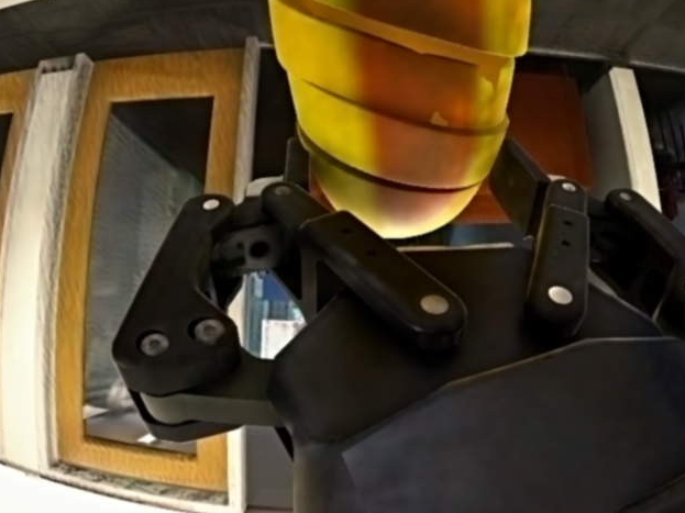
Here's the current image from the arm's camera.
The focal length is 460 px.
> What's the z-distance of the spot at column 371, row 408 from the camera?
Approximately 69 mm
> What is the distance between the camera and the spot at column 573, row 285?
Approximately 82 mm
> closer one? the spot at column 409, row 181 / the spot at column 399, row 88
The spot at column 399, row 88
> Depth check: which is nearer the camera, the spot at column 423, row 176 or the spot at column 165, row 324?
The spot at column 165, row 324
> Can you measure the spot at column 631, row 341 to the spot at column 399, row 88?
Approximately 90 mm
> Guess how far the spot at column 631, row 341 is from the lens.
Approximately 46 mm
